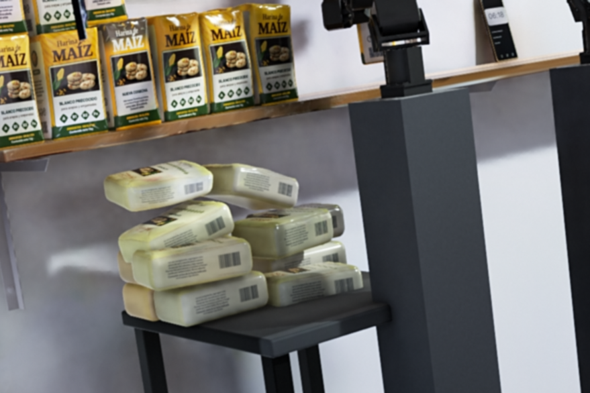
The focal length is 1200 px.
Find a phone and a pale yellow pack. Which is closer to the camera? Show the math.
Phone: pixel (495, 20), depth ≈ 288.4 cm
Pale yellow pack: pixel (162, 230), depth ≈ 206.9 cm
Compare the depths: 206.9 < 288.4
Closer to the camera: pale yellow pack
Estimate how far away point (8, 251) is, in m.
2.29
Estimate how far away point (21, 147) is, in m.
2.01
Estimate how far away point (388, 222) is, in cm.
196.3
